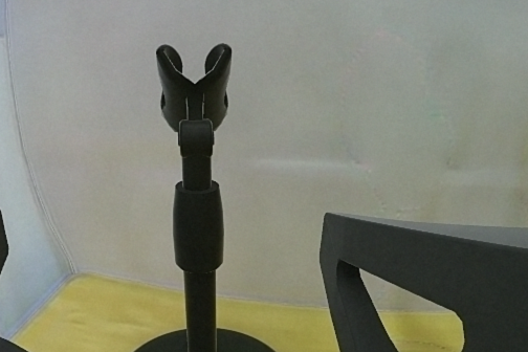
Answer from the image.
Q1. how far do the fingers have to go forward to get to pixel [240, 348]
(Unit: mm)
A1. Still 101 mm.

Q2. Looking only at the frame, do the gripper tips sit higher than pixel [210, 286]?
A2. Yes.

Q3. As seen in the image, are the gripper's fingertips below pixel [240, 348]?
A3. No.

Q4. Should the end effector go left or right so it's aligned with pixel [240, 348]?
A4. Right!

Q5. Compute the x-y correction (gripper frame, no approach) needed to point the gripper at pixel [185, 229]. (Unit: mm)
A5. Move the gripper 3 mm to the right and 33 mm down.

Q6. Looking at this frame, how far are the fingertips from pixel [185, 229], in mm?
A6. I'd put it at 74 mm.

